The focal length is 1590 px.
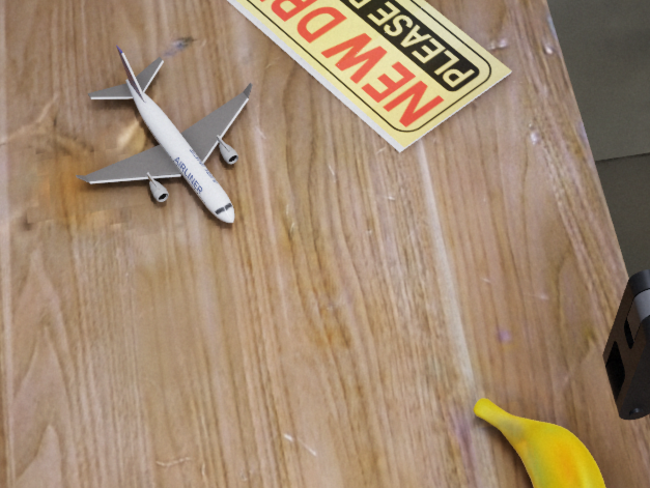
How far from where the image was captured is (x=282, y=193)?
1054 millimetres

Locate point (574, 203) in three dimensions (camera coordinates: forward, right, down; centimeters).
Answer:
(103.2, 16.2, -2.6)

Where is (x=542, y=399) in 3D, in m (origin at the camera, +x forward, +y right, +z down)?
(0.953, 0.130, 0.093)

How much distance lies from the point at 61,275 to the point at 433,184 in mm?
250

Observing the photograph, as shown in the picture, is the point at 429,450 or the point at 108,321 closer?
the point at 429,450

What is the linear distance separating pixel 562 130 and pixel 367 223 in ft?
0.488

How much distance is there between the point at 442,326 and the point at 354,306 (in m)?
0.057

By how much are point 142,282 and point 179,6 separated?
0.239 meters

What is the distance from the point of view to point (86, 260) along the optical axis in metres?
1.035

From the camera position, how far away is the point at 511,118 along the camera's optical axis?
1.075 metres

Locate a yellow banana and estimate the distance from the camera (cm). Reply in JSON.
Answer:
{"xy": [548, 467], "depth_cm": 89.3}

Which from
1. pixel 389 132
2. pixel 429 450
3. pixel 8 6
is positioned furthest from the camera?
pixel 8 6

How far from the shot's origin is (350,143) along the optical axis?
42.26 inches

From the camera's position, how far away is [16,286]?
1028 millimetres

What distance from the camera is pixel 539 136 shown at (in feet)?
3.494

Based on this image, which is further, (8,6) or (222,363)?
(8,6)

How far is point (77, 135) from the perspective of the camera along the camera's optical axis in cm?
109.5

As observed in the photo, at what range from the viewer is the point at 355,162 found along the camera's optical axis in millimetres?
1064
